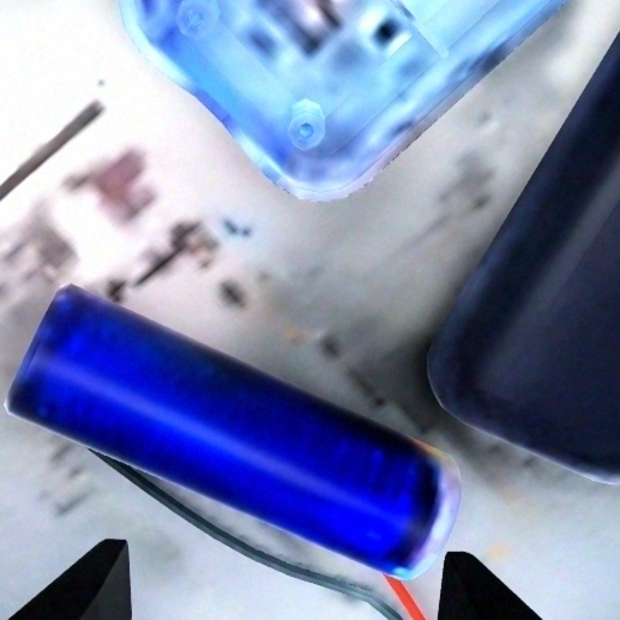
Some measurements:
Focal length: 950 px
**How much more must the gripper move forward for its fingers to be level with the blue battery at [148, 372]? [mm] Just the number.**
31

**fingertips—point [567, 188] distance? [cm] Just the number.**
6.7

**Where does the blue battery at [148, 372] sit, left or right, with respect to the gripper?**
left

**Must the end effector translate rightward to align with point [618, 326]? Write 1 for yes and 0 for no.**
1

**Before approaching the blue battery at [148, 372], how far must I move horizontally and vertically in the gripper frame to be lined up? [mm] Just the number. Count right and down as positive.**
(-20, -12)

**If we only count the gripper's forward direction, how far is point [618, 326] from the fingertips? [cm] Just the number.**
3.7

